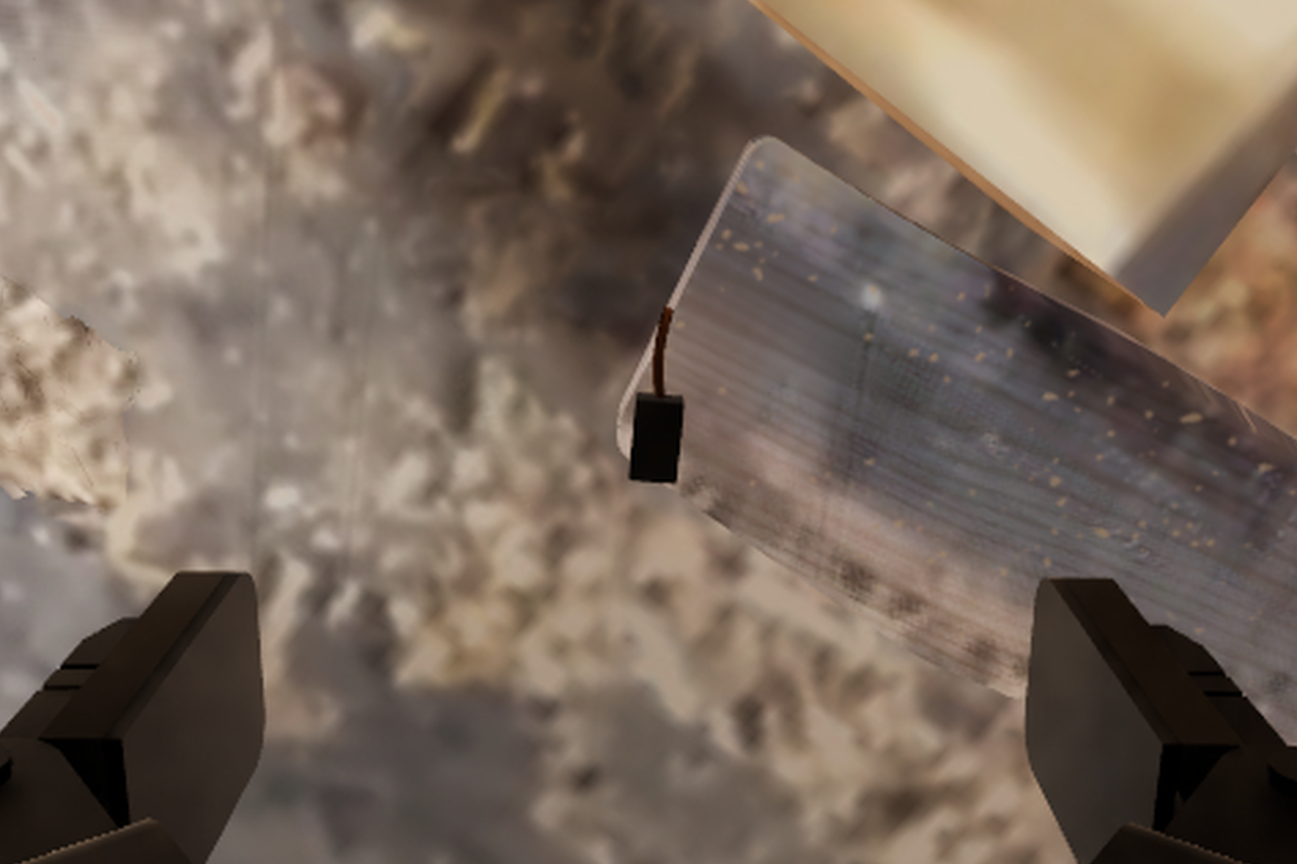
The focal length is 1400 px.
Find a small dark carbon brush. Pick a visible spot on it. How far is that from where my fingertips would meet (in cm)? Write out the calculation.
Where the fingertips would meet: at (646, 637), depth ~ 15.4 cm
Small dark carbon brush: at (662, 462), depth ~ 22.9 cm
Ahead = object depth - fingertip depth = 22.9 - 15.4 = 7.5 cm
Right of the fingertips ~ 0.1 cm
Down from the fingertips ~ -1.6 cm
Total distance = sqrt(ahead**2 + right**2 + down**2) = sqrt(7.5**2 + 0.1**2 + (-1.6)**2) = 7.7 cm
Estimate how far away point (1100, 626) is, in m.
0.13
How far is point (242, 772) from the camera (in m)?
0.14
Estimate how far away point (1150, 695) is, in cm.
11.9
